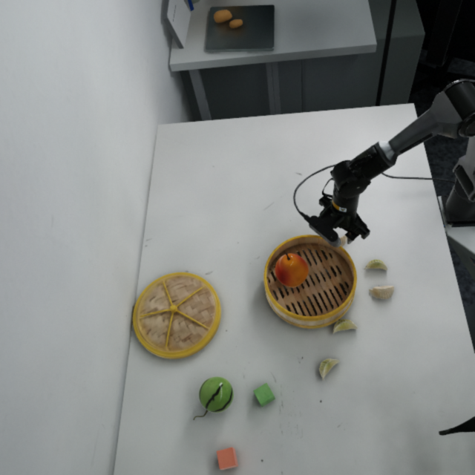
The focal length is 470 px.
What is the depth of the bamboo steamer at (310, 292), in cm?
114.5
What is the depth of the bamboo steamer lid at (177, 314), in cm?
112.1
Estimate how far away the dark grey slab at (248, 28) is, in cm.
171.2
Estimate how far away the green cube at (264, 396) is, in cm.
107.1
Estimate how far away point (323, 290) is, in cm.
112.5
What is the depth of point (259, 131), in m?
1.428
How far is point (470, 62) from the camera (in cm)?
246.8
